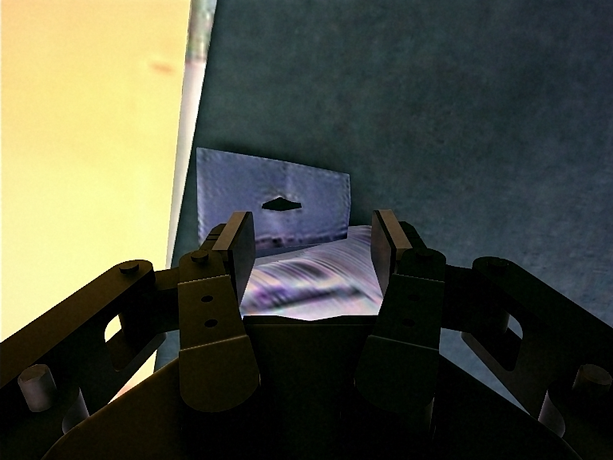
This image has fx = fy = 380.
How far is the surface at (182, 76) from me, looking through this camera? (Unit: centimetres)

19.4 centimeters

What's the distance between the surface at (536, 331) and the surface at (5, 89)? (Unit: centimetres)

24.4 centimeters

I want to know how far the surface at (383, 271) is from the surface at (443, 358). (Unit: centimetres)

5.7 centimeters

Which is nearer to the camera, would you say: the surface at (5, 89) or the surface at (246, 247)?

The surface at (246, 247)

What's nearer the camera in this picture, the surface at (340, 295) or the surface at (383, 271)?

The surface at (383, 271)

Can you tell how far the surface at (536, 331) is from the camera? (Unit: centimetres)

8.4 centimeters

I'd like the distance from the camera to the surface at (443, 358). (Unit: centimetres)

7.4 centimeters

